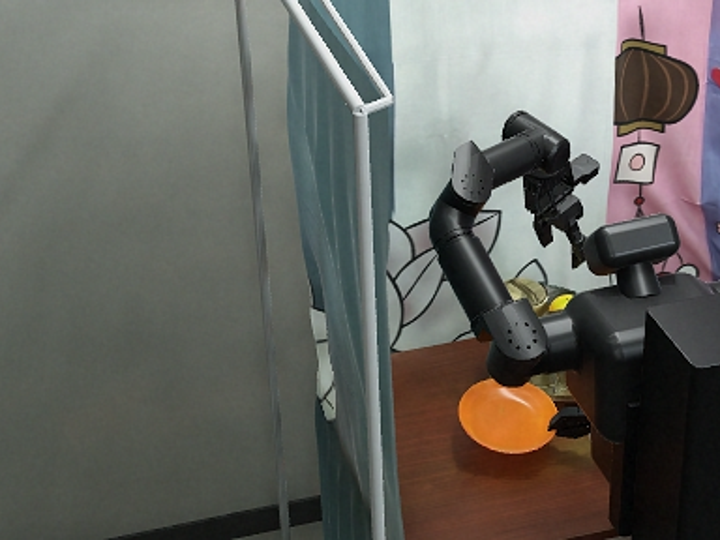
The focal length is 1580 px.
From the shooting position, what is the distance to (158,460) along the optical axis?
392.0cm

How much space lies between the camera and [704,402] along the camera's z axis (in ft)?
8.024

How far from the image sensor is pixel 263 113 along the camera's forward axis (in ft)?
11.521

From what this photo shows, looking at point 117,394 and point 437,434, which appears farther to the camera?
point 117,394

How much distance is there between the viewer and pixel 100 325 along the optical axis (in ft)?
12.059

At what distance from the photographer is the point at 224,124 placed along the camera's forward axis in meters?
3.499

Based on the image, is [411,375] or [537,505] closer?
[537,505]

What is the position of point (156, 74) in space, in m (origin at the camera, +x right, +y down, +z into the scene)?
(-0.439, -0.423, 3.393)

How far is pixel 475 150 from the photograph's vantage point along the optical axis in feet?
9.320

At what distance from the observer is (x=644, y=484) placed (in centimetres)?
269.2

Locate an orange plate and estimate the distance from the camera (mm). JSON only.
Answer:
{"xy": [516, 428], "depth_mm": 3162}

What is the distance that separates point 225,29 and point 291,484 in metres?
1.281

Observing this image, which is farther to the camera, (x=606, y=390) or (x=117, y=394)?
(x=117, y=394)

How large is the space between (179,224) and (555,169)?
3.275 feet

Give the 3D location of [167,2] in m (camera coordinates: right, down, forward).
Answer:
(-0.405, -0.564, 3.318)

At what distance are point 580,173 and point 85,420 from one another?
1.402 m

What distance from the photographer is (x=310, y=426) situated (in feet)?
13.110

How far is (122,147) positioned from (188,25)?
313mm
